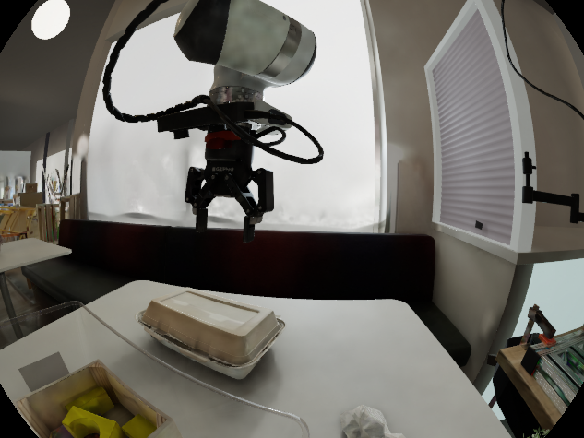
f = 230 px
[request] Could you estimate how far the takeout food container near (215, 323) is from the camera?
[reply] about 29 cm
[request] Give me the range from the camera to point (125, 258).
[reply] about 123 cm
[request] how far is the takeout food container near (215, 323) from point (410, 289) in real life
[reply] about 103 cm
[request] nearer the camera? point (141, 337) or point (410, 289)
[reply] point (141, 337)
[request] Find the depth of point (247, 288).
[reply] about 112 cm
[request] Say the depth of point (352, 282).
[reply] about 106 cm
[request] Is point (353, 422) nearer than 7 cm to the camera or not?
[reply] no
